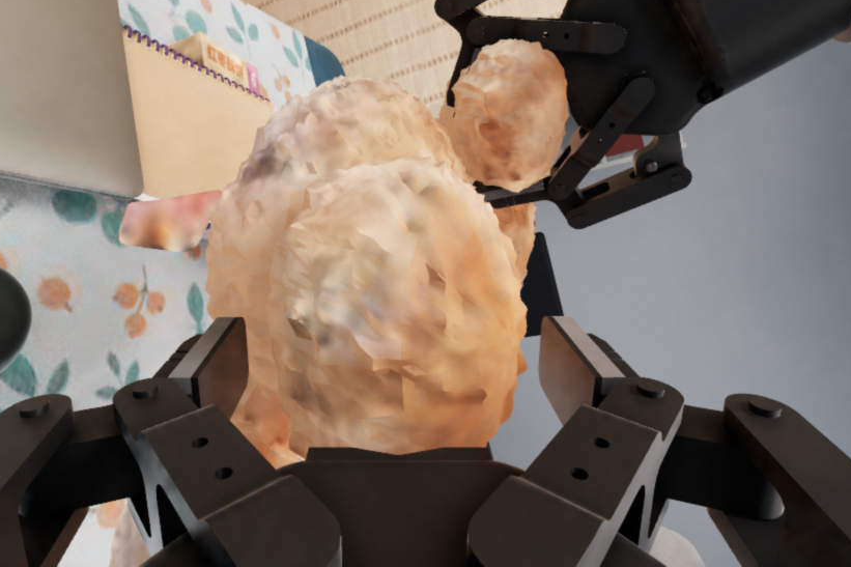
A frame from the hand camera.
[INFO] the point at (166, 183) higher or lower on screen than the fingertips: higher
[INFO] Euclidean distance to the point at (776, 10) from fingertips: 18.4 cm
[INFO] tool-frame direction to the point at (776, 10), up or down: up
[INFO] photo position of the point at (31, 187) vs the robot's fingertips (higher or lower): higher
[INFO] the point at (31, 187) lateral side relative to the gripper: left
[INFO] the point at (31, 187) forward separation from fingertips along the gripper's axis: 22.4 cm
